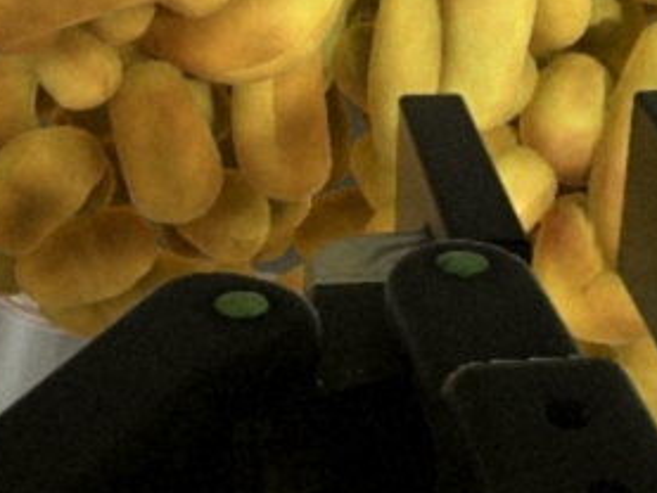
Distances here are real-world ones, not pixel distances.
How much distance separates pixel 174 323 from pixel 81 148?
0.396 ft

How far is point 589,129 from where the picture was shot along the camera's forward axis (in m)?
0.239

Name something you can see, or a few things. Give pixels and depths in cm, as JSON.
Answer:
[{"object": "puff", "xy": [29, 186], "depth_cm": 22.9}]

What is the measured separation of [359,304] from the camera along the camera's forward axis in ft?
0.437

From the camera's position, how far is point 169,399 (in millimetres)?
110

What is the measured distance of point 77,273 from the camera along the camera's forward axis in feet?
0.808

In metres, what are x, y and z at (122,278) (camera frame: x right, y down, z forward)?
(-0.033, 0.005, 0.249)

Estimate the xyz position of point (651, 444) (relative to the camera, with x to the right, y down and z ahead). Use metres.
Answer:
(0.019, 0.012, 0.097)

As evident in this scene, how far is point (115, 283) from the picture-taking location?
9.80 inches

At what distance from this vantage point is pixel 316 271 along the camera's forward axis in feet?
0.455

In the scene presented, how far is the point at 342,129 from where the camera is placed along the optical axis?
0.855ft

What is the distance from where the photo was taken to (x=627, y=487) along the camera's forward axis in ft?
0.304
